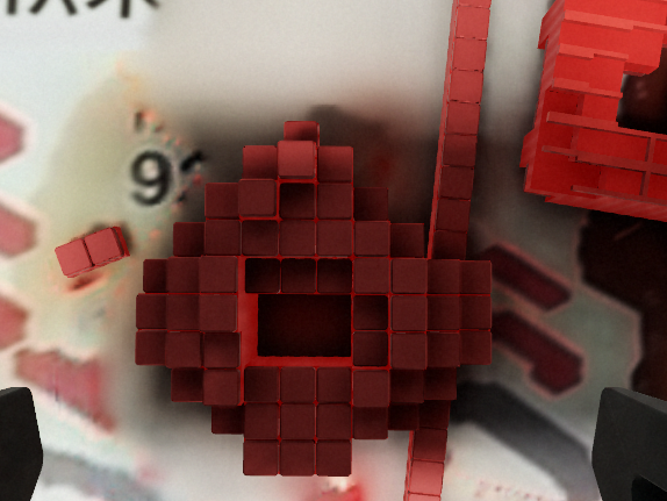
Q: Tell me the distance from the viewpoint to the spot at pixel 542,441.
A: The camera is 157 mm from the spot at pixel 542,441.
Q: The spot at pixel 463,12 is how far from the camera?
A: Roughly 154 mm from the viewpoint.
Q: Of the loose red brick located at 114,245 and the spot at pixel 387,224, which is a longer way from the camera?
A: I think the loose red brick located at 114,245.
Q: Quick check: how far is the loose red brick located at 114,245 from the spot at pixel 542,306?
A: Straight line: 97 mm.
